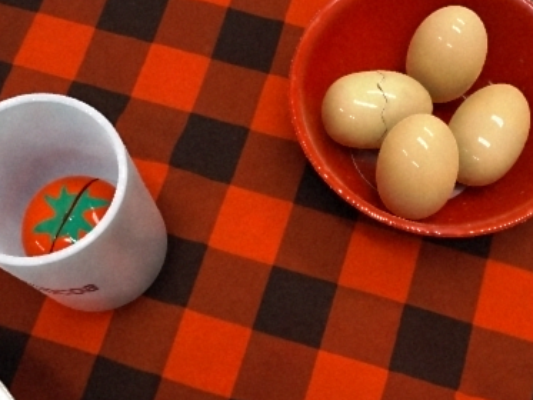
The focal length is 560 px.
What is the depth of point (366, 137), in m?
0.323
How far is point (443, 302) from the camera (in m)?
0.331
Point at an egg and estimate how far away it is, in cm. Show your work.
Location: (419, 183)
Edges: (417, 114), (417, 218)
Span in the image = 218 - 114 = 104 px
Real span ~ 5.7 cm
Depth = focal length * real span / span in the image = 560 * 5.7 / 104 = 30.7 cm
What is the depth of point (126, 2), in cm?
38.1
